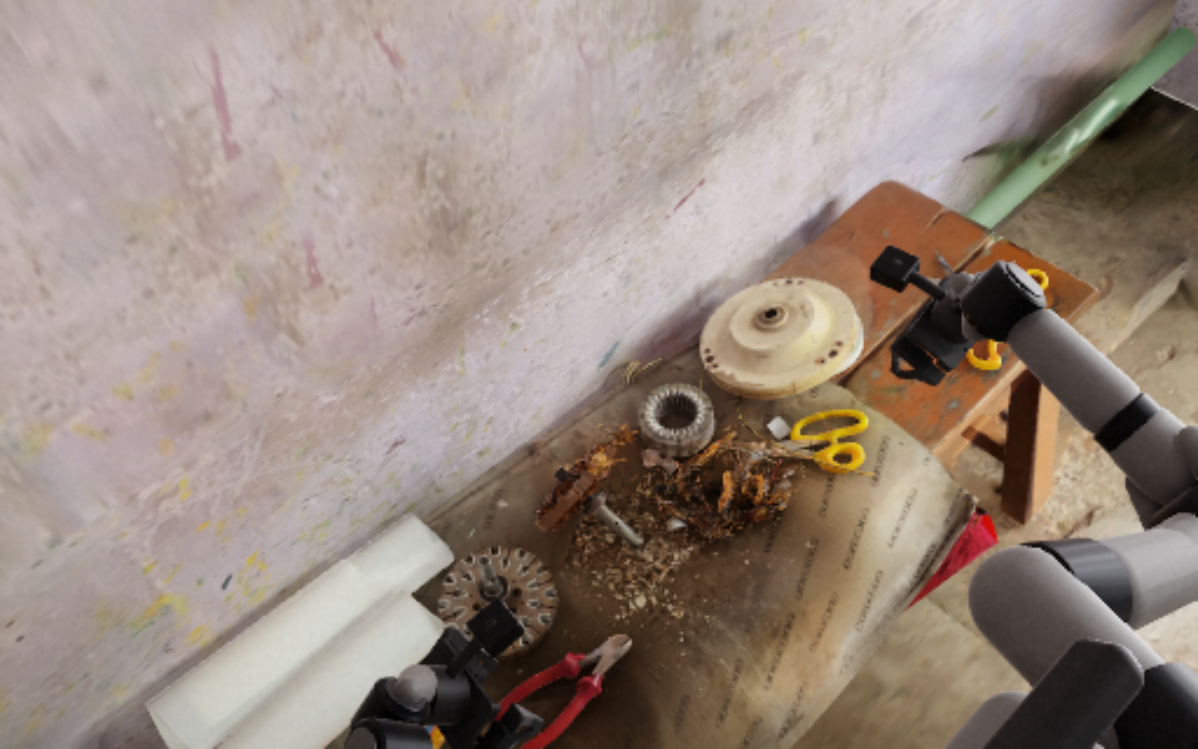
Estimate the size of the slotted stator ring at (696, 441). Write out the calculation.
Actual span: about 9.3 cm
Opposite edges: (639, 420), (713, 420)
Apparent span = 713 - 639 = 74 px
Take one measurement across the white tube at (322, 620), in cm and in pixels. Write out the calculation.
Actual span: about 36.0 cm
Opposite edges: (163, 737), (437, 536)
Apparent span = sqrt((437 - 163)^2 + (737 - 536)^2) = 340 px
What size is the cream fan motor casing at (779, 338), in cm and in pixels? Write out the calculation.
Actual span: about 20.0 cm
Opposite edges: (704, 363), (855, 313)
Apparent span = sqrt((855 - 704)^2 + (363 - 313)^2) = 159 px
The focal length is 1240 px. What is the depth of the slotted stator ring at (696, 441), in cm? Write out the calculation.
Depth = focal length * actual span / apparent span = 1240 * 9.3 / 74 = 155.8 cm
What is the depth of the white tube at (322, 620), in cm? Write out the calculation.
Depth = focal length * actual span / apparent span = 1240 * 36.0 / 340 = 131.3 cm
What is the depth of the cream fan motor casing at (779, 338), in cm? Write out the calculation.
Depth = focal length * actual span / apparent span = 1240 * 20.0 / 159 = 156.0 cm
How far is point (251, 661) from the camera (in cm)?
134.3
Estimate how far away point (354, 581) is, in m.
1.403
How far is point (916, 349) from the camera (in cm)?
137.3
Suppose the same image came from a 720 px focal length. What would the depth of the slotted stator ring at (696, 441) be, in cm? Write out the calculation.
Depth = focal length * actual span / apparent span = 720 * 9.3 / 74 = 90.5 cm
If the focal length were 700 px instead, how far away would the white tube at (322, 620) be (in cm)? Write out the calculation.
Depth = focal length * actual span / apparent span = 700 * 36.0 / 340 = 74.1 cm
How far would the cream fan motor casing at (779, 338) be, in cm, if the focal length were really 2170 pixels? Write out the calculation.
Depth = focal length * actual span / apparent span = 2170 * 20.0 / 159 = 273.0 cm
